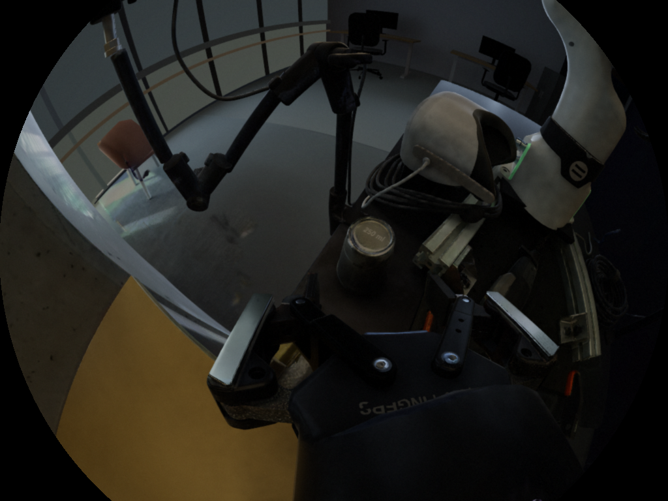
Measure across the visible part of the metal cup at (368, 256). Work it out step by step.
Actual span: about 5.2 cm
Endpoints: (341, 249), (391, 262)
Span in pixels = sqrt((391 - 341)^2 + (262 - 249)^2) = 52 px
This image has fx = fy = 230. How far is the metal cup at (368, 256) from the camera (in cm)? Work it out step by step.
Depth = focal length * actual span / span in pixels = 230 * 5.2 / 52 = 23.0 cm
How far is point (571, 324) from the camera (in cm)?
20.3
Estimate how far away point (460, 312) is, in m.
0.095
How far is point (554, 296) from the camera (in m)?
0.241
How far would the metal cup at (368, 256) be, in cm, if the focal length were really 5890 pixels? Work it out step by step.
Depth = focal length * actual span / span in pixels = 5890 * 5.2 / 52 = 589.0 cm
